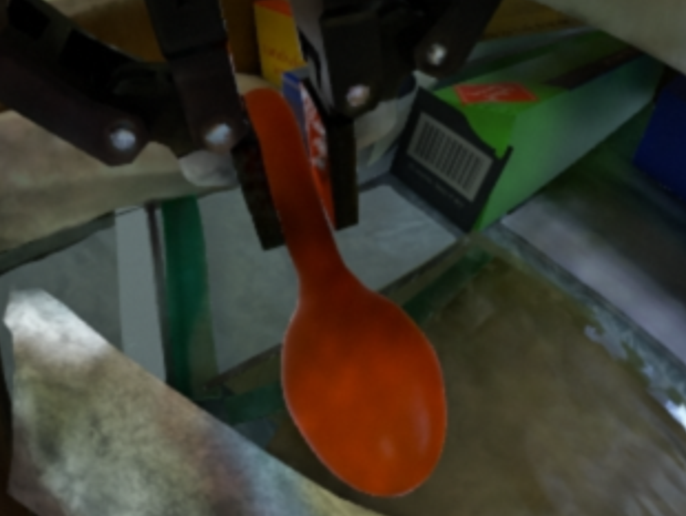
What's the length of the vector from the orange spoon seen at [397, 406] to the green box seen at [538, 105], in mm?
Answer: 122 millimetres
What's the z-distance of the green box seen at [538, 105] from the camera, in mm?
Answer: 150 millimetres
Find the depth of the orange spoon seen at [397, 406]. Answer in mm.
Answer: 83 millimetres
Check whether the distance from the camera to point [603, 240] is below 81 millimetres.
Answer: No
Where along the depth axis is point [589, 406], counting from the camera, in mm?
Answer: 132 millimetres
